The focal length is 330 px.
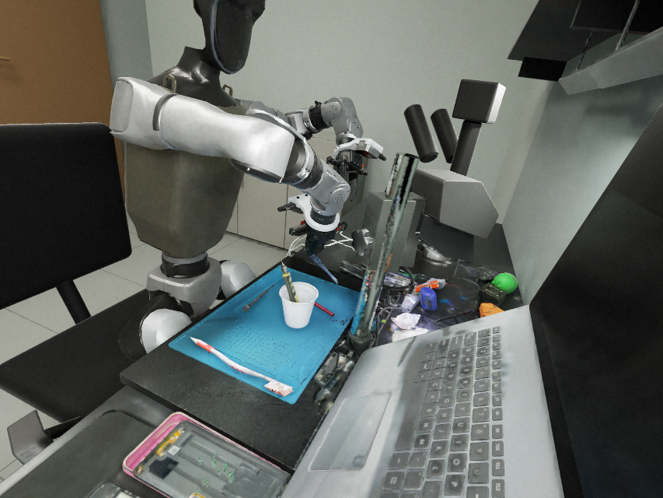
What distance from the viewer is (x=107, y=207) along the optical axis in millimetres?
990

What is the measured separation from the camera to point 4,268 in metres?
0.807

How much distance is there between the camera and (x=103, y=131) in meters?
0.924

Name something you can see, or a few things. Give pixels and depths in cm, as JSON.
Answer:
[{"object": "upright pole", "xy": [403, 164], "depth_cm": 43.1}, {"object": "plastic cup", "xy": [294, 320], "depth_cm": 58.6}]

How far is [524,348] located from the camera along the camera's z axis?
1.113ft

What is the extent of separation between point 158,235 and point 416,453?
0.540 m

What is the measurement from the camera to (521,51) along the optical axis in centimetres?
101.5

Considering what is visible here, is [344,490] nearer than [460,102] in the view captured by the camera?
Yes

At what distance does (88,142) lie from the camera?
0.894 m

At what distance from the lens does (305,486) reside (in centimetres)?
33.5

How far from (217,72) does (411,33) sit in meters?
1.916

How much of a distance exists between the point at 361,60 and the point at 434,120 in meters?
1.892

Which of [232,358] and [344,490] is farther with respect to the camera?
[232,358]

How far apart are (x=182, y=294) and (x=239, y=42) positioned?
1.541ft

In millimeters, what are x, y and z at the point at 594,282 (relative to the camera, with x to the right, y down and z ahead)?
(229, 29, 268)

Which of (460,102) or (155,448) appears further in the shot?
(460,102)

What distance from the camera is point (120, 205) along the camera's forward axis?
3.358ft

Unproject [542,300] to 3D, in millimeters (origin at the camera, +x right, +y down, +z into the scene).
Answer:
(245, 60, 362)
